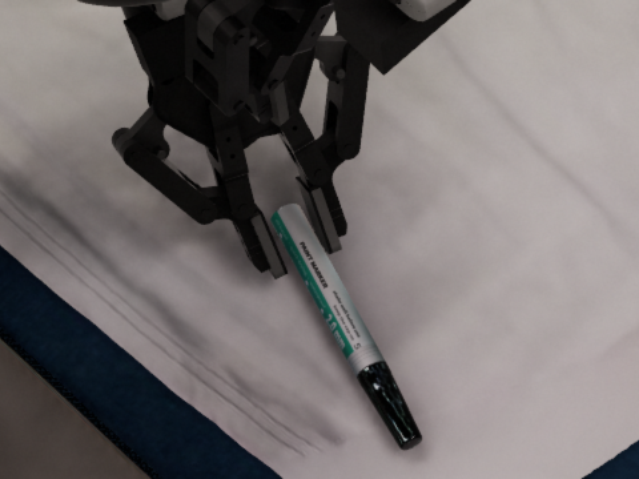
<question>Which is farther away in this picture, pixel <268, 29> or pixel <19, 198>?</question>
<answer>Pixel <19, 198>.</answer>
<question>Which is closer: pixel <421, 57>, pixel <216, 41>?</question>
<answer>Pixel <216, 41>.</answer>
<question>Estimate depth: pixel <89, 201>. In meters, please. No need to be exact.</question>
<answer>Approx. 1.7 meters.</answer>
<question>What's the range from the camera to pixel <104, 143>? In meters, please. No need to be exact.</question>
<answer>Approx. 1.7 meters.</answer>
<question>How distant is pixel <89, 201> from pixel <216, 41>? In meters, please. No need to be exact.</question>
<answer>Approx. 0.4 meters.</answer>
